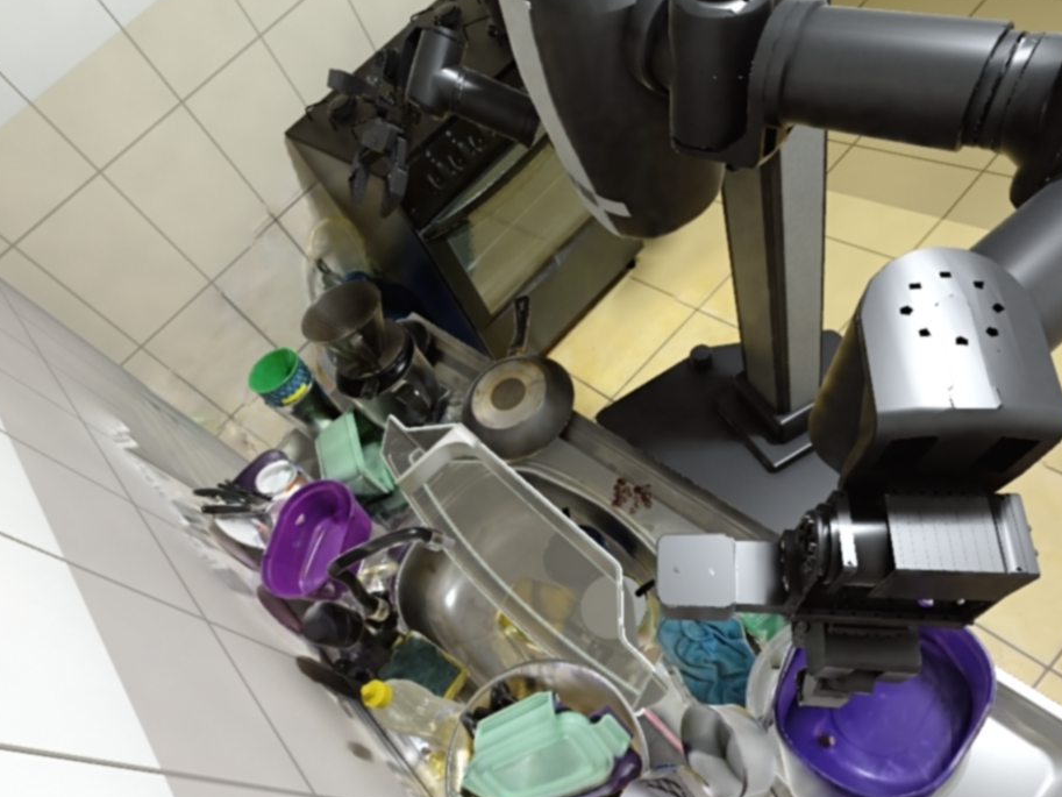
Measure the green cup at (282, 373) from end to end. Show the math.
Actual span ≈ 9.1 cm
Edges: (260, 397), (299, 357)
Span in the image = √((299 - 260)² + (397 - 357)²) = 56 px
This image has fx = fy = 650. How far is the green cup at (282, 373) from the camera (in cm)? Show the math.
Depth = focal length × actual span / span in the image = 650 × 9.1 / 56 = 105.6 cm
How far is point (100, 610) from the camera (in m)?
0.592
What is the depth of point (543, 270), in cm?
200.1
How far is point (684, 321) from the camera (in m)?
2.133
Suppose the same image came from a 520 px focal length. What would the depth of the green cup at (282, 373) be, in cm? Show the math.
Depth = focal length × actual span / span in the image = 520 × 9.1 / 56 = 84.5 cm
